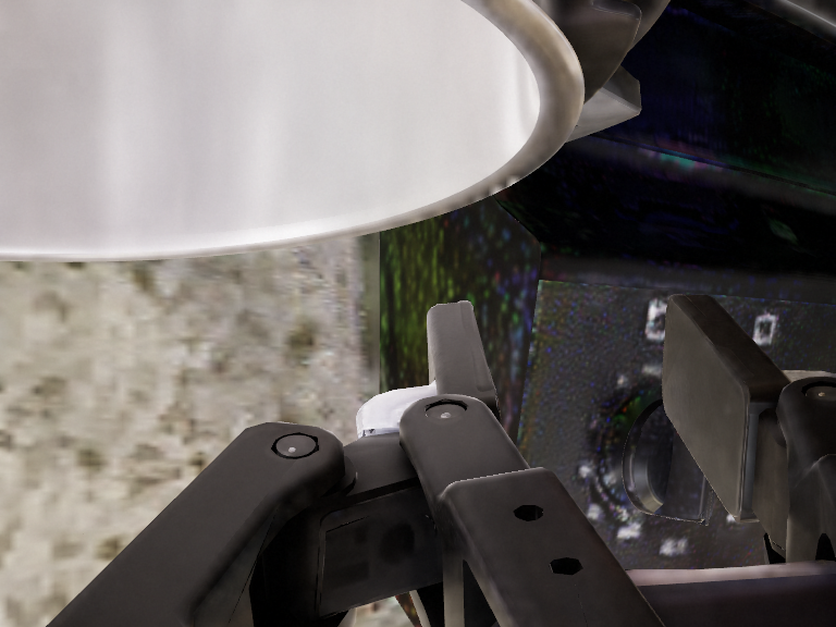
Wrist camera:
how far forward along the gripper's pointing direction is the spot at [112, 17] relative to the finger tips
[millimetres] -> 135 mm
is it lined up with the spot at [309, 166] within 22 mm or not
(yes/no) -> No
Euclidean distance, fingertips → the spot at [445, 113] in millimetres? -> 79 mm
What translation, sideways and vertical only, points the jaws at the spot at [112, 17] in millimetres? -> Left: 105 mm, up: 42 mm
